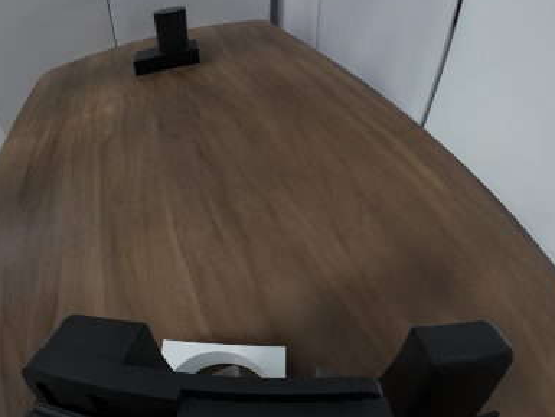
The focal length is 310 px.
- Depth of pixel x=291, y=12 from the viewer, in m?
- 0.713 m
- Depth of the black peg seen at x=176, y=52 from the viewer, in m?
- 0.476 m
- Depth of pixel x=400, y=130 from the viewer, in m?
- 0.366 m
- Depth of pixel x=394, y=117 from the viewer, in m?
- 0.387 m
